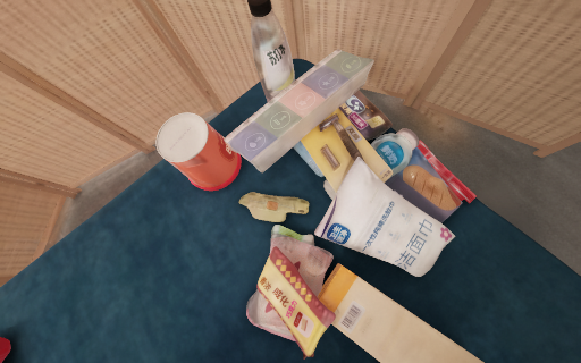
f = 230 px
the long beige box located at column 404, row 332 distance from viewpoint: 30 centimeters
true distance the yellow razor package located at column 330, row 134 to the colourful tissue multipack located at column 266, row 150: 12 centimeters
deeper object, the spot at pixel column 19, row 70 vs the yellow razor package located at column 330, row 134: The spot at pixel column 19, row 70
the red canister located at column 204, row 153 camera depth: 36 centimeters
